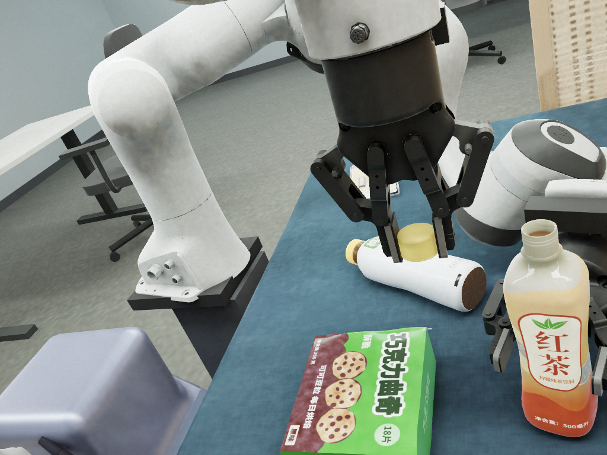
how far away is pixel (279, 292) from pixel (522, 340)
In cm, please. Use a full sentence. -> distance from pixel (522, 340) to pixel (279, 292) is roughly 45.3 centimeters
How far is the bottle seen at (544, 292) from me, looking through this camera (cm)? Use a full sentence. -> From the look of it, the bottle seen at (544, 292) is 39.7 centimeters from the camera.
Which object, pixel (279, 292) or pixel (395, 244), has more distance to the camera? Use a full sentence. -> Between pixel (395, 244) and pixel (279, 292), the one that lies farther from the camera is pixel (279, 292).
How far into the scene is pixel (125, 58), counting from the camera (cm)? Use a full sentence. -> The z-distance from the camera to pixel (125, 58) is 73.2 centimeters.
What's the distance to pixel (200, 409) from the camera position (cm)? Use a full sentence. -> The camera is separated from pixel (200, 409) by 66.3 centimeters.
Quick one: depth of pixel (522, 340) (cm)? Use a full sentence. -> Pixel (522, 340) has a depth from the camera of 43.9 centimeters.
I want to know how far pixel (125, 105) is from the camera. In cm, please. Use a full sentence. -> Pixel (125, 105) is at a depth of 66.6 centimeters.
How much distance separates the camera from pixel (359, 336) (cm)? Use a full sentence. -> From the look of it, pixel (359, 336) is 60.1 centimeters from the camera.
